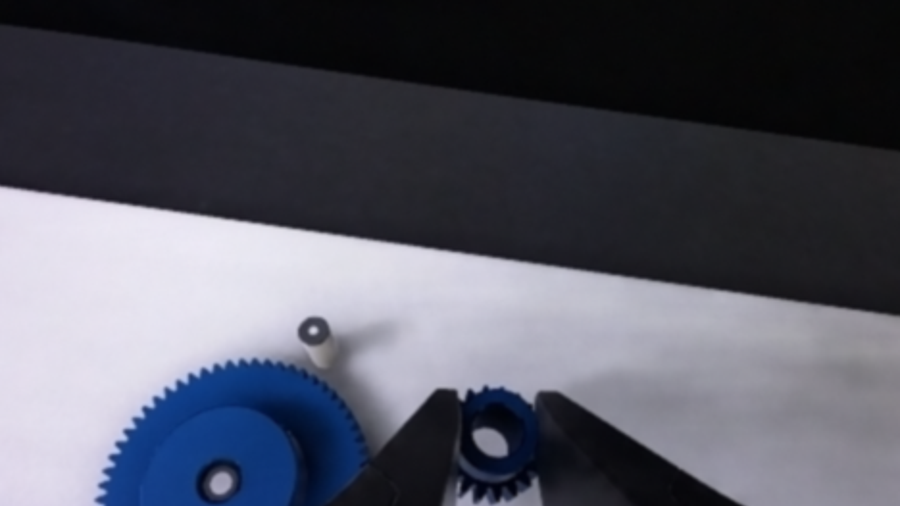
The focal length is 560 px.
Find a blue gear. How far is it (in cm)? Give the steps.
Position in the image: (489, 481)
Edges: (498, 389), (498, 501)
Apparent size = 501 - 389 = 112 px
True size ≈ 2.2 cm
Distance from the camera = focal length * true size / apparent size = 560 * 2.2 / 112 = 11.0 cm
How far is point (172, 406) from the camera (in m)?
0.139
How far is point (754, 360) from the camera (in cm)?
16.1
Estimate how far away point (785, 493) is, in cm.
14.6
